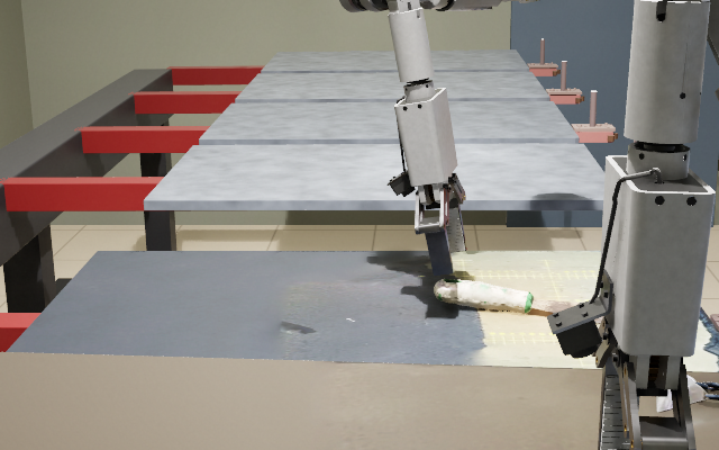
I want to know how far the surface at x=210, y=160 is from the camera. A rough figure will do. about 2.12 meters
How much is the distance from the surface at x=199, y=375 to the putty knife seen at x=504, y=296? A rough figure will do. about 0.41 meters
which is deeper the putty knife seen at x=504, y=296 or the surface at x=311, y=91 the surface at x=311, y=91
